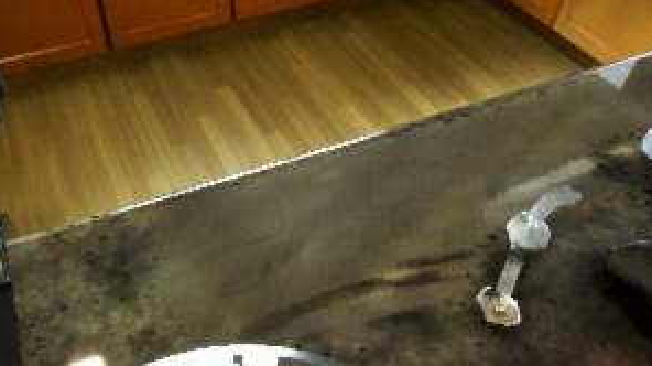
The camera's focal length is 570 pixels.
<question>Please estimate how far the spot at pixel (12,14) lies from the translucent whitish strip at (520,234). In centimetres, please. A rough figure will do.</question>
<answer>180 centimetres.</answer>
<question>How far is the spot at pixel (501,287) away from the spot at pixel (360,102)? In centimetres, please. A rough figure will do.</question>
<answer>169 centimetres.</answer>
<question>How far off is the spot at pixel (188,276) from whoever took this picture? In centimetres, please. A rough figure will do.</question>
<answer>31 centimetres.</answer>
